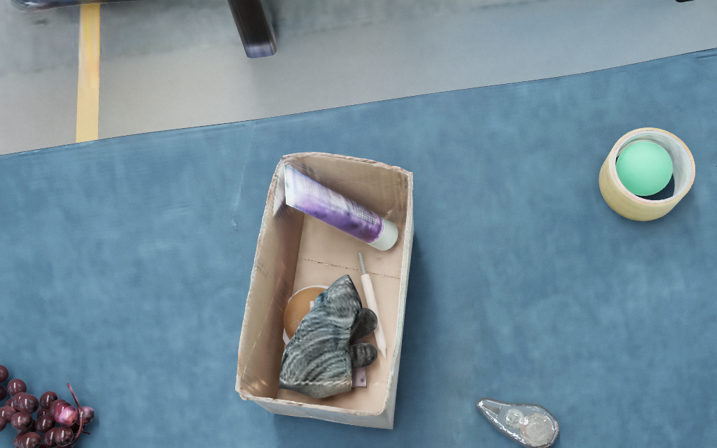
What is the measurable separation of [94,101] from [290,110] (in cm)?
42.8

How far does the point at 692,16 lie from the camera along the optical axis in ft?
6.087

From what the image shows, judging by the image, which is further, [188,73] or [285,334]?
[188,73]

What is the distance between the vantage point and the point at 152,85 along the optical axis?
6.131 ft

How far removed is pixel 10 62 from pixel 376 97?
2.662ft

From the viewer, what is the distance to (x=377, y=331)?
916 millimetres

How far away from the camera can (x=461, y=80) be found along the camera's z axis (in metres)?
1.837

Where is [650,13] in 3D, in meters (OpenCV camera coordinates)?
(0.629, -0.453, 1.862)

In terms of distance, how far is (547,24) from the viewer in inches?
73.47

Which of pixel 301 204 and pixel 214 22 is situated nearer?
pixel 301 204

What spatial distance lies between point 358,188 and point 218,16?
115.9 cm

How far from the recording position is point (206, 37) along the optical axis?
1898 millimetres

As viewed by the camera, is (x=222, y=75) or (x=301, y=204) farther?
(x=222, y=75)

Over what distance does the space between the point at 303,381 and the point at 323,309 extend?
79 millimetres

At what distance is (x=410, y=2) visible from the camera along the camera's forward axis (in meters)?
1.899

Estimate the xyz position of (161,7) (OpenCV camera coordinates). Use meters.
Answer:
(-0.439, -0.482, 1.926)

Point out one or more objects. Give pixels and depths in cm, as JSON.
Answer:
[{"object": "brown jelly cup", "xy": [300, 306], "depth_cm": 87.0}, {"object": "yellow tape roll", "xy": [616, 201], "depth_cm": 93.8}, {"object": "green ball", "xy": [650, 175], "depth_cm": 91.6}, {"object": "dark red grapes", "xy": [28, 404], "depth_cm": 87.1}, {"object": "small teardrop-shaped container", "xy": [514, 416], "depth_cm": 88.6}, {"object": "white pen", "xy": [364, 277], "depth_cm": 93.4}]

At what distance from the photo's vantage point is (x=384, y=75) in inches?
72.79
